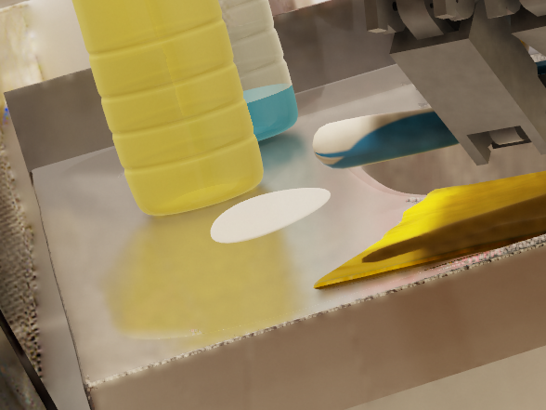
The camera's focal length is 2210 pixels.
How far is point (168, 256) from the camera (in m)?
0.845
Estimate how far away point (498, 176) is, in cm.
106.8
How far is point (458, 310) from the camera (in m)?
0.653
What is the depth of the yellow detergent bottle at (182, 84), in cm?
94.5
